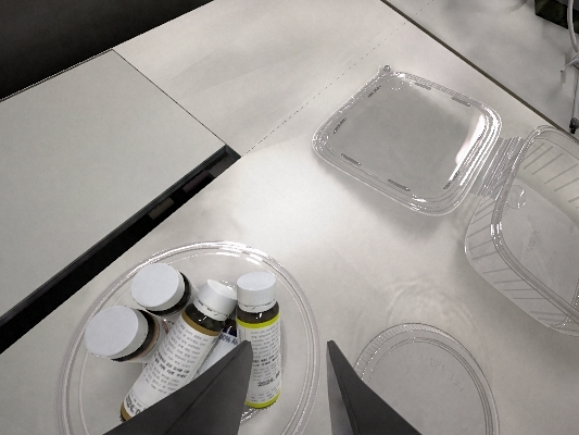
(1) how far past the point at x=352, y=58 is the point at x=529, y=14, depth-wise
Write numbers in words.
Solution: One hundred nine millimetres
(2) Please tell me the depth of the point at x=327, y=411 as seen from the camera. Write numbers in words.
Solution: One hundred ninety-six millimetres
(3) Has the clear plastic container at x=413, y=151 got more than 200 millimetres of space between it and the camera? (yes/no)
Solution: Yes
